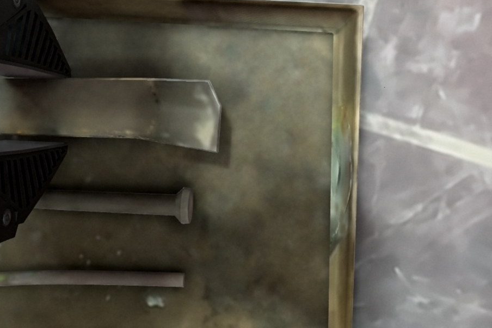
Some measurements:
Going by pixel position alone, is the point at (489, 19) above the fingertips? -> Yes.
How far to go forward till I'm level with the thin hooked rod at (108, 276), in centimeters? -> Around 1.4 centimeters to go.
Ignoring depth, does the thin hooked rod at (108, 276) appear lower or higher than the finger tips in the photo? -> The thin hooked rod at (108, 276) is lower in the photo.
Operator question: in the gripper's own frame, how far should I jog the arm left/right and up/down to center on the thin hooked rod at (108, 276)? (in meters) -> Move the gripper 0.026 meters to the right and 0.075 meters down.
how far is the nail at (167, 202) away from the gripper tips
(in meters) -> Looks like 0.068 meters.
